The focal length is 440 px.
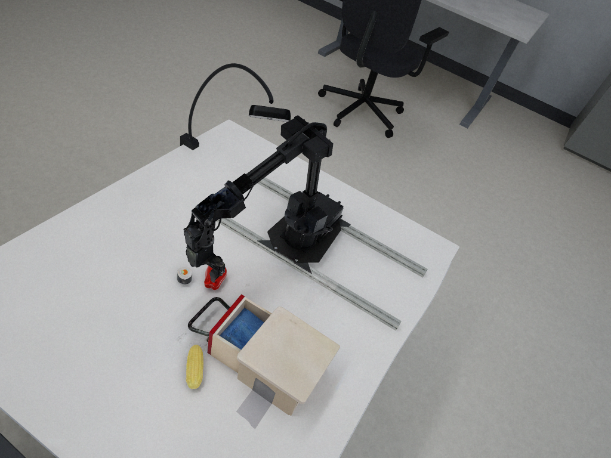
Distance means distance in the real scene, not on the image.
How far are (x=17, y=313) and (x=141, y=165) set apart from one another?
1530mm

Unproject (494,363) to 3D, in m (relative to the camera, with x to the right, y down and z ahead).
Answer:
(0.838, 0.595, 1.949)

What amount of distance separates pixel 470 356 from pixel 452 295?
325mm

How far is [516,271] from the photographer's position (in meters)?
2.380

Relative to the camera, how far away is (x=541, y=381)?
1.935m

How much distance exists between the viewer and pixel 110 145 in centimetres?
239.3

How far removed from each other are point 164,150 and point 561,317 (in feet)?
7.444

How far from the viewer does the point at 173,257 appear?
109.9cm

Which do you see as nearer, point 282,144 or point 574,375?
point 282,144

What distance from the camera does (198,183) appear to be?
1294mm

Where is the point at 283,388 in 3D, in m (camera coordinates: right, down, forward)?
(-0.042, 0.298, 0.821)

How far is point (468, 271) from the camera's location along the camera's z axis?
230.2 cm

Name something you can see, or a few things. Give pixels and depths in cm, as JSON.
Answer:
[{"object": "wooden drawer cabinet", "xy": [296, 356], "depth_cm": 87.1}, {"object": "corn", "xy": [196, 358], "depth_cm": 90.0}]

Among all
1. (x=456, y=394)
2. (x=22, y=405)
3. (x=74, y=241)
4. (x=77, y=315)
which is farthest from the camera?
(x=456, y=394)

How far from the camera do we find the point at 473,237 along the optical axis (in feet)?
8.193

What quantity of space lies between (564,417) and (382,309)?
1276 mm

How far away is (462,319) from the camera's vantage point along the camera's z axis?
81.77 inches

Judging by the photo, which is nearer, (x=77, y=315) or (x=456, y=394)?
(x=77, y=315)
